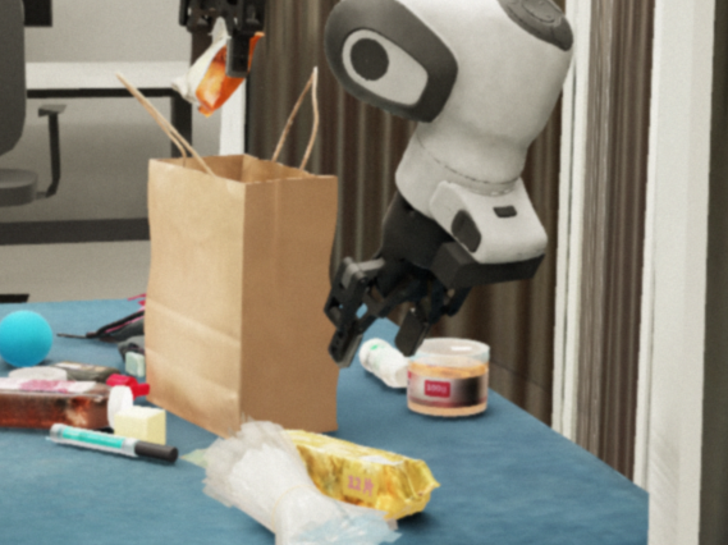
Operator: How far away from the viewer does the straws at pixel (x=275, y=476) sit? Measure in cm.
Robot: roughly 148 centimeters
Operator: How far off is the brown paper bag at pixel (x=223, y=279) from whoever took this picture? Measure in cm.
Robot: roughly 175 centimeters
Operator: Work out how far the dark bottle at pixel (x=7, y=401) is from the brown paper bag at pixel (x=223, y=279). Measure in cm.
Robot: roughly 24 centimeters
